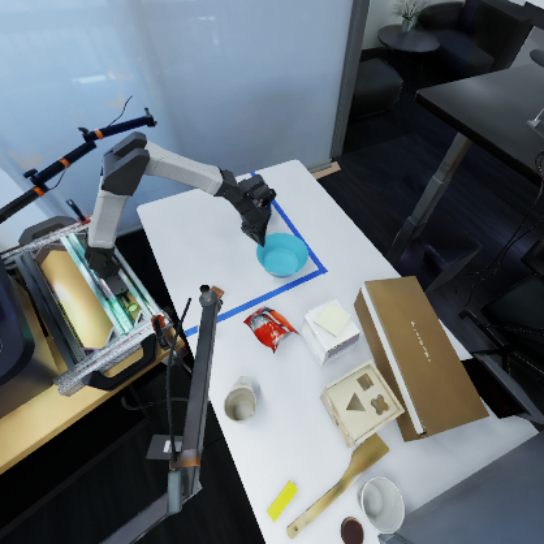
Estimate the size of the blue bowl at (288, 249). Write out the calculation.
Real size ≈ 16.3 cm
Edge pixels: (265, 237), (298, 270)
Apparent size = √((298 − 265)² + (270 − 237)²) = 47 px
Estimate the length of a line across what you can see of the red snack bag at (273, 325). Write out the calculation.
Real size ≈ 9.7 cm
Edge pixels: (258, 339), (283, 317)
Apparent size = √((283 − 258)² + (339 − 317)²) = 33 px
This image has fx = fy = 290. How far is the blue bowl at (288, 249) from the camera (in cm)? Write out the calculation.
Distance = focal length × real size / apparent size = 290 × 16.3 / 47 = 100.6 cm
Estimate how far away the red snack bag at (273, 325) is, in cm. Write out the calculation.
Distance = focal length × real size / apparent size = 290 × 9.7 / 33 = 85.2 cm
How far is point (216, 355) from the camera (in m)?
0.860
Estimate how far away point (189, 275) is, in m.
1.006
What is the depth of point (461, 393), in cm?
73.7
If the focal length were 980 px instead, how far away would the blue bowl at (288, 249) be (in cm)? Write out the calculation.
Distance = focal length × real size / apparent size = 980 × 16.3 / 47 = 339.9 cm
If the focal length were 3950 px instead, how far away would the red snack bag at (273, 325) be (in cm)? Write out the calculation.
Distance = focal length × real size / apparent size = 3950 × 9.7 / 33 = 1161.1 cm
